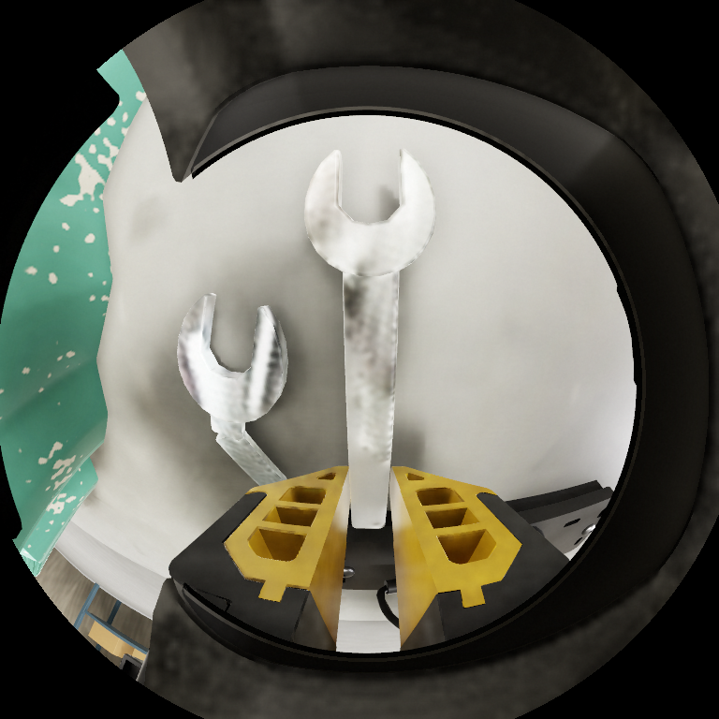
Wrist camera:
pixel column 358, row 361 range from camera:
7 cm
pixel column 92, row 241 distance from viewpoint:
7 cm
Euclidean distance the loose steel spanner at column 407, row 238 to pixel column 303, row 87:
5 cm
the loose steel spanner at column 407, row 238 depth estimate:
6 cm
